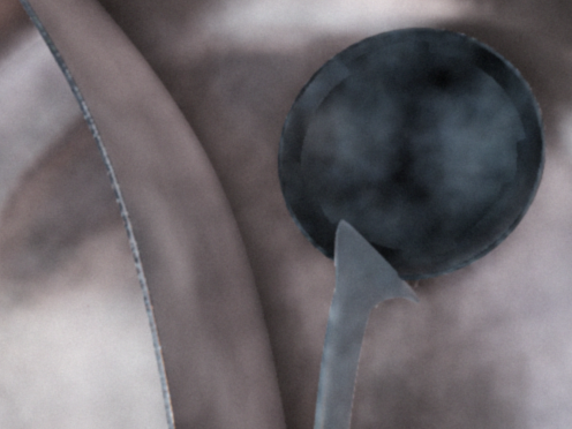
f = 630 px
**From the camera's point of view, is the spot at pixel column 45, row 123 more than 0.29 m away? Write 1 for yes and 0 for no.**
0

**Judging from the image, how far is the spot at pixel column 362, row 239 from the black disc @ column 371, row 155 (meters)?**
About 0.035 m

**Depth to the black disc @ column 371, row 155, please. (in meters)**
About 0.179 m

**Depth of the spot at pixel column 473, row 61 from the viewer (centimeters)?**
About 16.3 cm

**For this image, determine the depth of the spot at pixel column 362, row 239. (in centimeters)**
About 15.4 cm

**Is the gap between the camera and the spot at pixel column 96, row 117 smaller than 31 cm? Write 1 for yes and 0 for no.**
1

